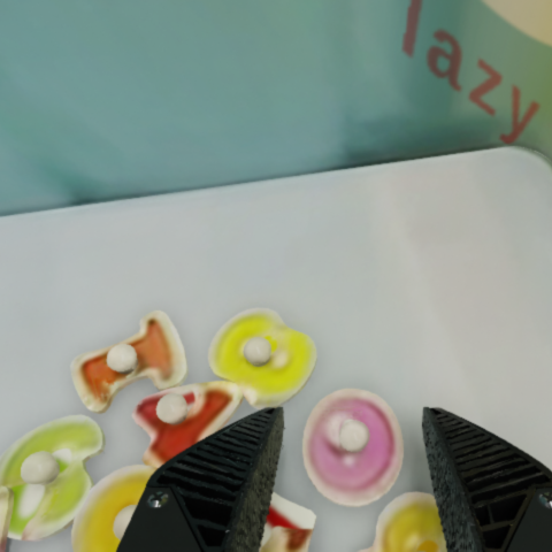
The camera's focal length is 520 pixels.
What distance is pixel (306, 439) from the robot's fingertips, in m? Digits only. 0.031
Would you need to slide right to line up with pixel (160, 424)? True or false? False.
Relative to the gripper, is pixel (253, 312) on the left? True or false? True.
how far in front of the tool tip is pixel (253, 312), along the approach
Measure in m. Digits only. 0.060
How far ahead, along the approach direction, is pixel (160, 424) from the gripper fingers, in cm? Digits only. 1.7
